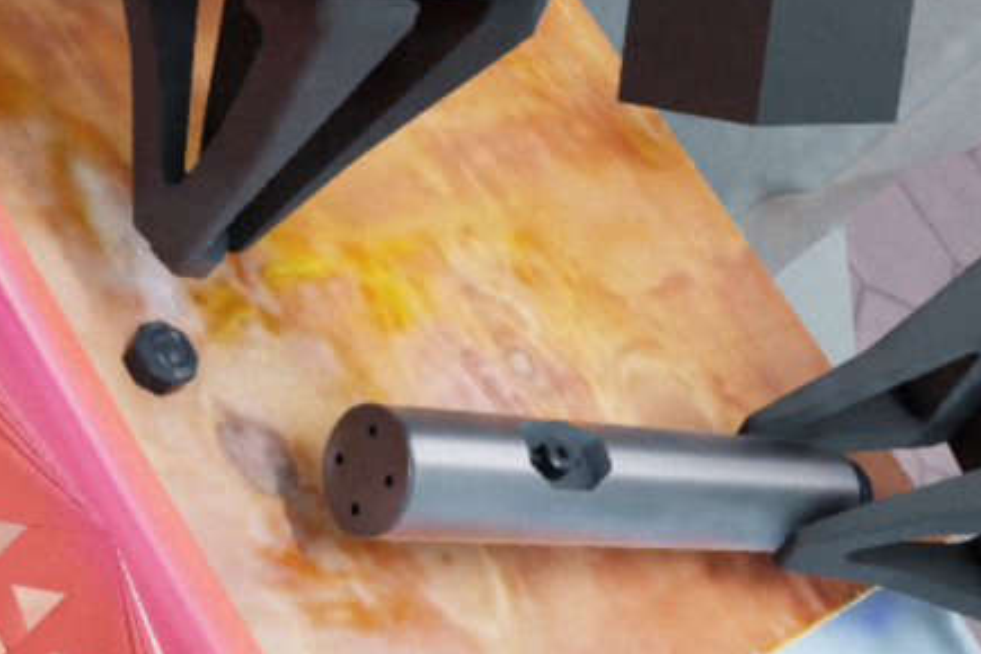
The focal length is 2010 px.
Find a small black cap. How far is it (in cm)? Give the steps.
Pixel: (158, 346)
Endpoints: (133, 331), (186, 385)
Apparent size = sqrt((186 - 133)**2 + (385 - 331)**2) = 76 px
True size ~ 1.5 cm
Depth = focal length * true size / apparent size = 2010 * 1.5 / 76 = 39.7 cm
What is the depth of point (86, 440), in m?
0.259
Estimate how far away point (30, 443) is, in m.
0.260
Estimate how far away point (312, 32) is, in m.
0.324
